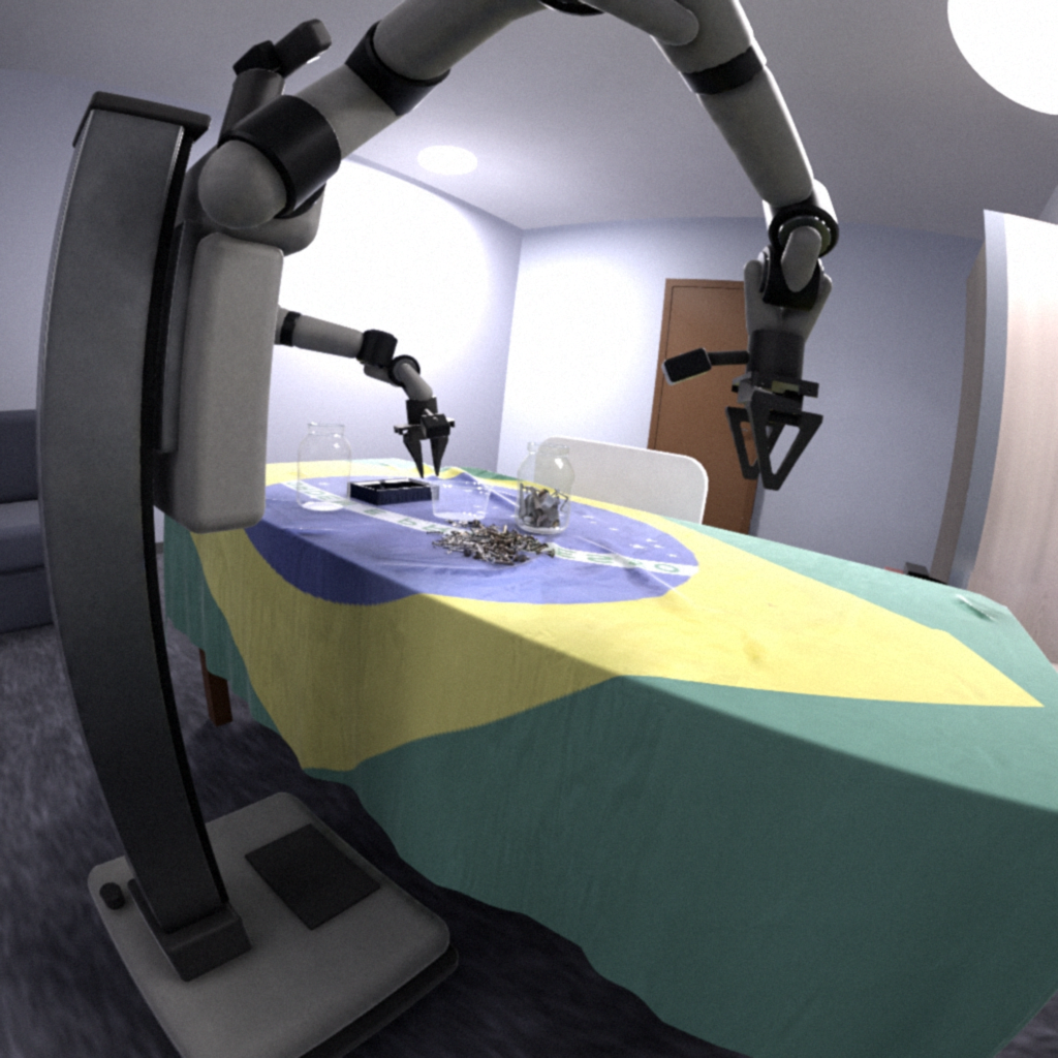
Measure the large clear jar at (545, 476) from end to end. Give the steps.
Real size ≈ 16.1 cm
Edges: (541, 533), (548, 443)
Size in pixels = √((548 - 541)² + (533 - 443)²) = 90 px
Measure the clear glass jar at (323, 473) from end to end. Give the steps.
Real size ≈ 16.1 cm
Edges: (321, 511), (326, 423)
Size in pixels = √((326 - 321)² + (511 - 423)²) = 88 px
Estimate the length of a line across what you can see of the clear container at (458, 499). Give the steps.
Real size ≈ 10.3 cm
Edges: (432, 498), (487, 502)
Size in pixels = √((487 - 432)² + (502 - 498)²) = 55 px
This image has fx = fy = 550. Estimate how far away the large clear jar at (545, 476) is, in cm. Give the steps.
Distance = focal length · real size / size in pixels = 550 · 16.1 / 90 = 98.4 cm
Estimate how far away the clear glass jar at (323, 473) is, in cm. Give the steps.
Distance = focal length · real size / size in pixels = 550 · 16.1 / 88 = 100.6 cm
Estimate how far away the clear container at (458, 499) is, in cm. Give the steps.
Distance = focal length · real size / size in pixels = 550 · 10.3 / 55 = 103.0 cm
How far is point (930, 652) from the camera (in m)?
0.559
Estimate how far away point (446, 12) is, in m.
0.271
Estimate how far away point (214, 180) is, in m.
0.304
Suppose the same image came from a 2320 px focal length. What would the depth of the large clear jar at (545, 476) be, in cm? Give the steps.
Distance = focal length · real size / size in pixels = 2320 · 16.1 / 90 = 415.0 cm
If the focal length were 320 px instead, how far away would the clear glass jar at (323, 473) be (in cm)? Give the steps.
Distance = focal length · real size / size in pixels = 320 · 16.1 / 88 = 58.5 cm
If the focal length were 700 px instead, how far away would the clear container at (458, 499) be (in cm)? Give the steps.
Distance = focal length · real size / size in pixels = 700 · 10.3 / 55 = 131.1 cm
